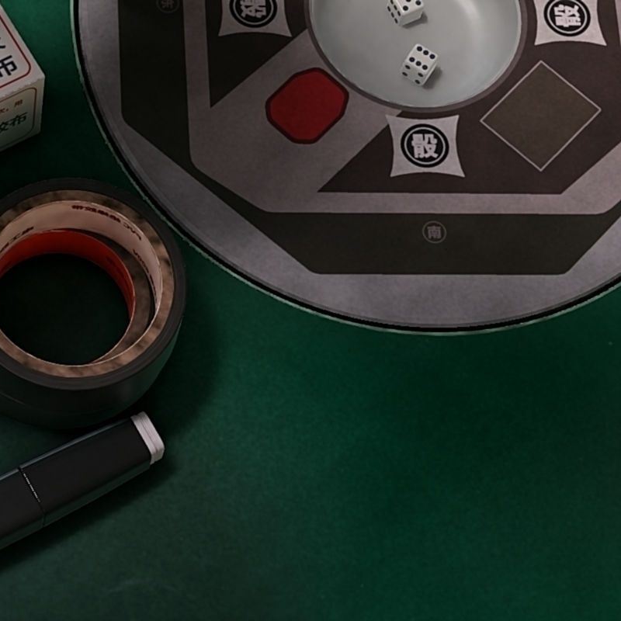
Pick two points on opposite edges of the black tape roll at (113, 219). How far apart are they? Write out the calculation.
True size ≈ 6.2 cm
Opposite edges: (72, 177), (72, 412)
Size in pixels = 412 − 177 = 235 px
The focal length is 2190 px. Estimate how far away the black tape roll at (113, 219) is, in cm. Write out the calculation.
Distance = focal length × true size / size in pixels = 2190 × 6.2 / 235 = 57.8 cm
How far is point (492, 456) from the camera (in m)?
0.593
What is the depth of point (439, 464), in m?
0.591
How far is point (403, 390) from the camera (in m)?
0.598
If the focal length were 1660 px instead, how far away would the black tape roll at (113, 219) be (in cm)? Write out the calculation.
Distance = focal length × true size / size in pixels = 1660 × 6.2 / 235 = 43.8 cm
